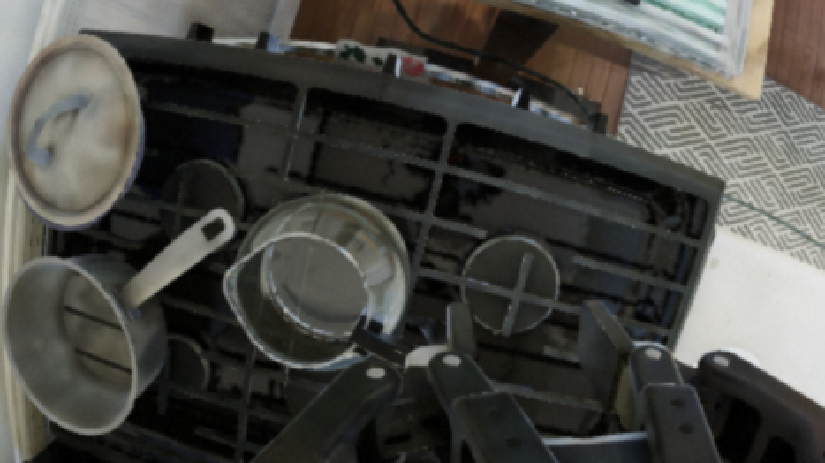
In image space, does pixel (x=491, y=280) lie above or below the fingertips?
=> Pixel (x=491, y=280) appears above the fingertips in the image.
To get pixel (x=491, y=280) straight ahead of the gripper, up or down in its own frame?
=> The gripper should go down.
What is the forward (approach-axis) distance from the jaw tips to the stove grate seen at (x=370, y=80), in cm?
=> 33.6cm along the approach axis.
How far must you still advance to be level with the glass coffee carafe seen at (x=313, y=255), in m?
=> 0.309m from the fingertips.
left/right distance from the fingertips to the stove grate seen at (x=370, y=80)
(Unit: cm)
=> Estimate: 9.1cm to the left.
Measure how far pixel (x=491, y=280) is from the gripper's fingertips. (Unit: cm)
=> Something like 36.3cm.
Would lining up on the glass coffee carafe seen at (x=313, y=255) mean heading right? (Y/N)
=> N
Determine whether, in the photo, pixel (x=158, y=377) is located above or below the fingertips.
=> Pixel (x=158, y=377) appears below the fingertips in the photo.
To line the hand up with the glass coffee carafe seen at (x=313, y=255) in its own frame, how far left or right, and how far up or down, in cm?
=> You'd move 14.7cm to the left and 6.6cm down.
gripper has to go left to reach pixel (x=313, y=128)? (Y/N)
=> Y
